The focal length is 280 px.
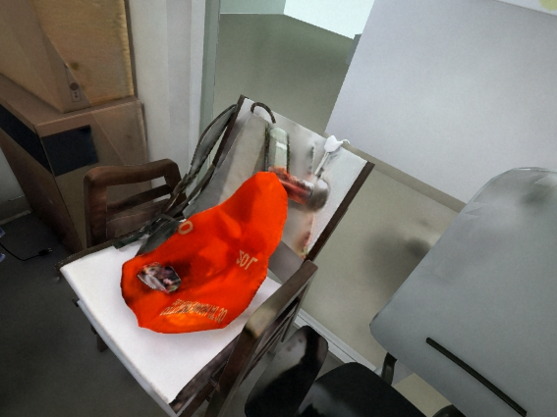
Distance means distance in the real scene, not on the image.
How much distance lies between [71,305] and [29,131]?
736 millimetres

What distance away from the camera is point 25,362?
99.1 centimetres

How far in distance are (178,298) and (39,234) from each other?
116.5cm

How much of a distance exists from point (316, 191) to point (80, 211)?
88.5 cm

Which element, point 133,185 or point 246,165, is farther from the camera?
point 133,185

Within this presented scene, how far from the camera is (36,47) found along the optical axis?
717mm

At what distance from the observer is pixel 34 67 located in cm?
77.5

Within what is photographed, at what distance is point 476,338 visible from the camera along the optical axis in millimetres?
634

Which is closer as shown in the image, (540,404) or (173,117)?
(540,404)

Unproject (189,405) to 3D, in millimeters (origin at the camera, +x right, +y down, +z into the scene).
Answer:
(-207, 452, 655)

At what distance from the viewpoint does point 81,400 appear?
95.7 centimetres

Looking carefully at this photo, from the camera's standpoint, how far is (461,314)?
0.635 m

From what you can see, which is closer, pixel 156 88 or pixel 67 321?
pixel 156 88

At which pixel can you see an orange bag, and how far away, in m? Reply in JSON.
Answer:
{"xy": [226, 269], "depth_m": 0.718}

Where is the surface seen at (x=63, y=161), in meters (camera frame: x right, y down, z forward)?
(-0.698, -0.154, 0.880)

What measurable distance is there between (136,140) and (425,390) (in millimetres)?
1599

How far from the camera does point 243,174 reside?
0.774 metres

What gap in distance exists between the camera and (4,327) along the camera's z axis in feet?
3.440
